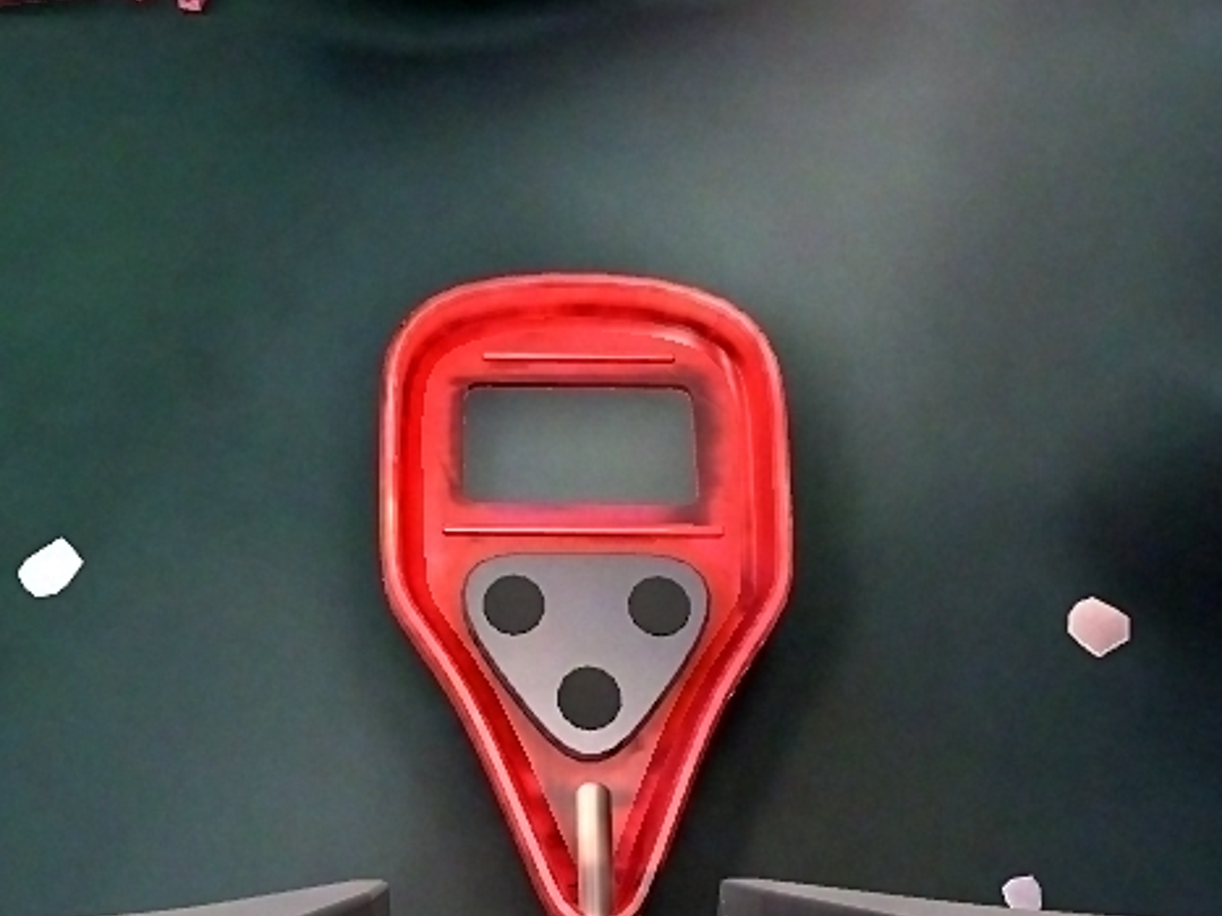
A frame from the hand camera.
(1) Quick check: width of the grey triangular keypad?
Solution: 2.1 centimetres.
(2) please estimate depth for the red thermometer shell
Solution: 17.2 centimetres.
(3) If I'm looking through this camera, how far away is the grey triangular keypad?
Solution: 15.9 centimetres.
